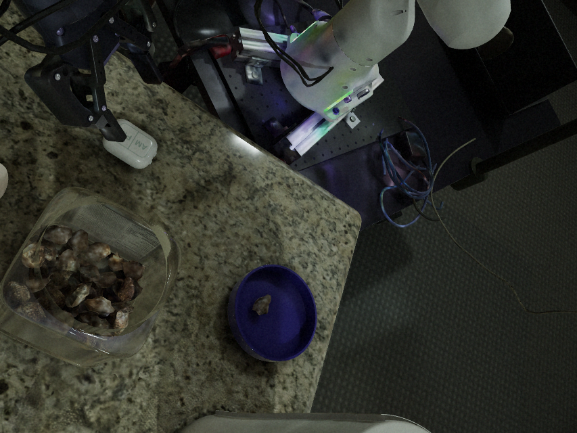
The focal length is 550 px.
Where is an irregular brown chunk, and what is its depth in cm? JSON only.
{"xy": [82, 292], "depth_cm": 50.5}
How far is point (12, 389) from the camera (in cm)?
51.0
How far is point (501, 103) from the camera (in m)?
1.498
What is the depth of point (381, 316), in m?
2.044
